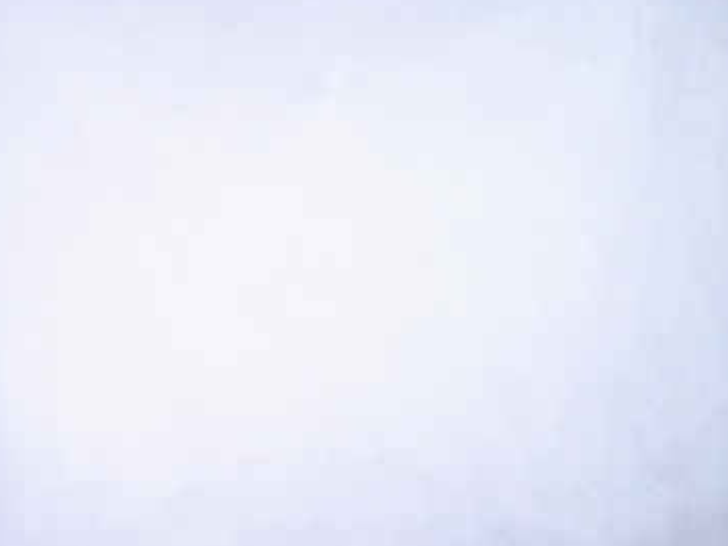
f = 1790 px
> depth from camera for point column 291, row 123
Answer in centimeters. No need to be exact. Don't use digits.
Eight centimetres
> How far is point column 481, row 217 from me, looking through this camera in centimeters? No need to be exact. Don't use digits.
Eight centimetres
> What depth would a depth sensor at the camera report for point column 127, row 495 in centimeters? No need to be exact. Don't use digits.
Eight centimetres
